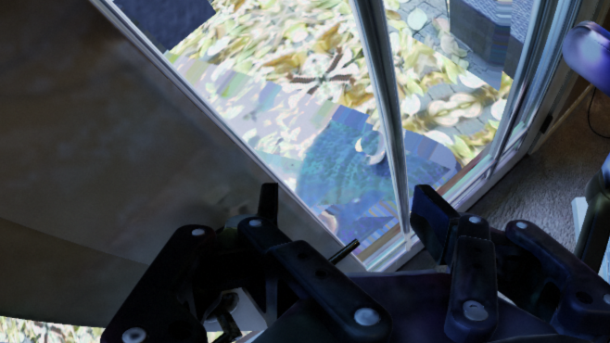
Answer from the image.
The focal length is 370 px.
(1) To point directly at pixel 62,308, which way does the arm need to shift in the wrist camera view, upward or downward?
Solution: Down
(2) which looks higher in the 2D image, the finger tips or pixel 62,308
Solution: The finger tips
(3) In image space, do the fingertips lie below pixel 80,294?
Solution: No
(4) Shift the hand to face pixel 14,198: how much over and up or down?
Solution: Left 191 mm, down 7 mm
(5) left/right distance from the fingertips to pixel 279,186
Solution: Left 30 mm
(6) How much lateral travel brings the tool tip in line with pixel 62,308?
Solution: Left 238 mm
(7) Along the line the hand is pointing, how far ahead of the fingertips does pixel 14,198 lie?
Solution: 10 mm
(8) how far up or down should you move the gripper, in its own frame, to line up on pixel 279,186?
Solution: Down 62 mm
